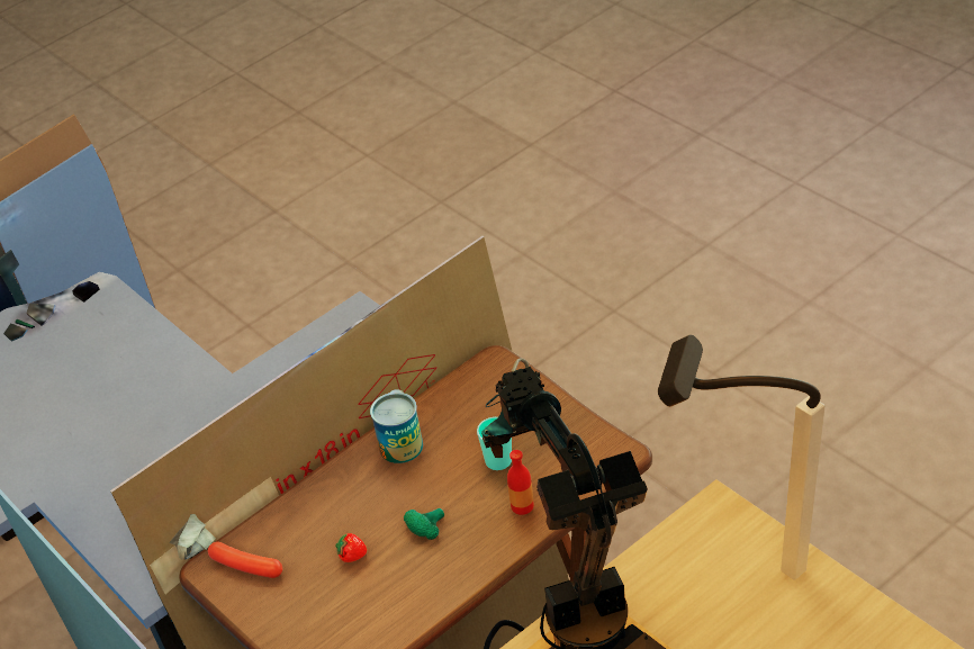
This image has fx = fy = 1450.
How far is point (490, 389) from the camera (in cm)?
214.6
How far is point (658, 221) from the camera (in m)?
3.42
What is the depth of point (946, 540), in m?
2.71
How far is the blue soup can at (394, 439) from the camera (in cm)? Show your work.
Actual size ≈ 6.4 cm
Edge pixels: (377, 443), (421, 434)
Size in the image = √((421 - 377)² + (443 - 434)²) = 45 px
Distance from the camera = focal length × actual size / size in the image = 1450 × 6.4 / 45 = 206.2 cm
